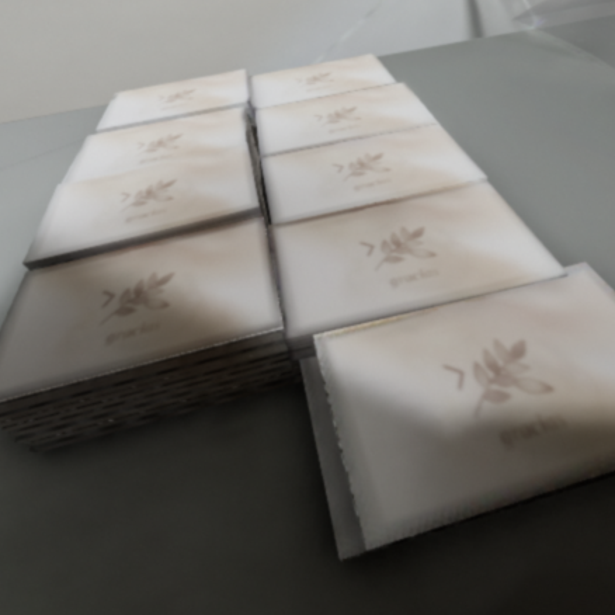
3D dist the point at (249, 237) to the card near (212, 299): 3 cm.
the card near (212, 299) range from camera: 11 cm.
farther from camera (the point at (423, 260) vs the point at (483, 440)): The point at (423, 260).
